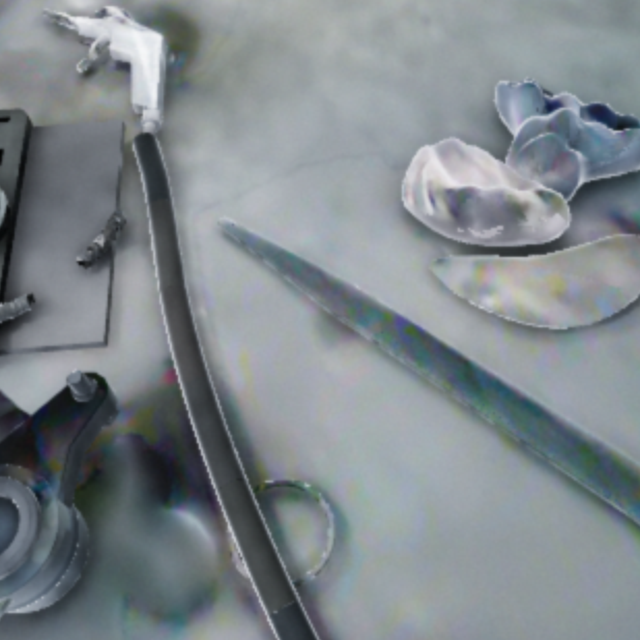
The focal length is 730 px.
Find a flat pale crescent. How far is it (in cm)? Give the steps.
Position in the image: (612, 274)
Edges: (540, 255), (549, 326)
Size in the image = √((549 − 540)² + (326 − 255)²) = 72 px
Physical size ≈ 4.6 cm
Depth = focal length × physical size ÷ size in the image = 730 × 4.6 ÷ 72 = 46.6 cm
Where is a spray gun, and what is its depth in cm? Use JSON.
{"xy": [123, 40], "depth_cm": 56.1}
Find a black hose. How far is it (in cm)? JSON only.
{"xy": [179, 315], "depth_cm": 43.9}
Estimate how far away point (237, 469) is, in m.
0.390
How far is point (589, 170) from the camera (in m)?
0.481
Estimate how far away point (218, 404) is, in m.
0.416
